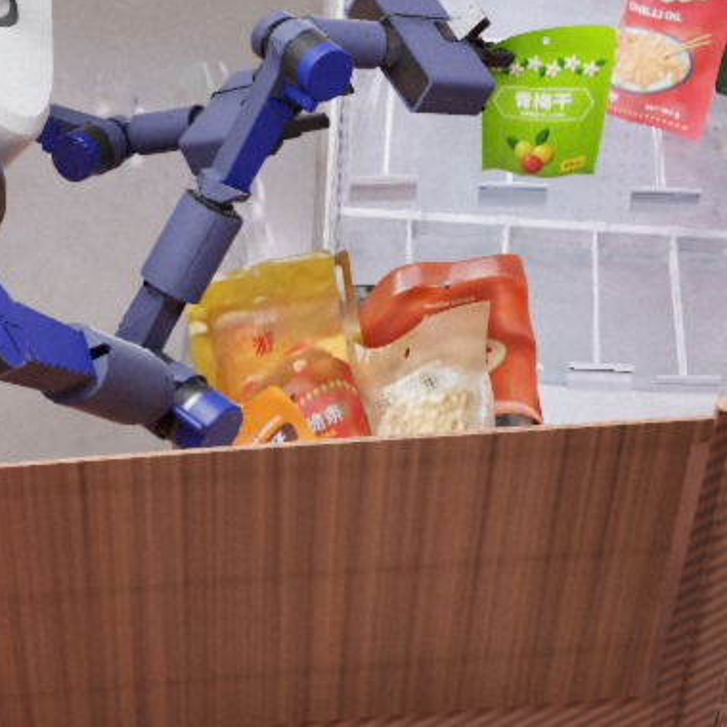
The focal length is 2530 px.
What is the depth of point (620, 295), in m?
3.453
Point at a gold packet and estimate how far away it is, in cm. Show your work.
Position in the image: (343, 278)
Opposite edges: (338, 252), (354, 342)
Apparent span = √((354 - 338)² + (342 - 252)²) = 91 px
Real span ≈ 10.2 cm
Distance from the camera = focal length × real span / apparent span = 2530 × 10.2 / 91 = 283.6 cm
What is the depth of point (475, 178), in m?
3.320
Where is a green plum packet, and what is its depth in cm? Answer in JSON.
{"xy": [542, 83], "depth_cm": 259.5}
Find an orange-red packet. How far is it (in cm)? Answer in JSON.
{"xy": [418, 282], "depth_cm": 273.7}
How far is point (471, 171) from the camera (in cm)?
331.0
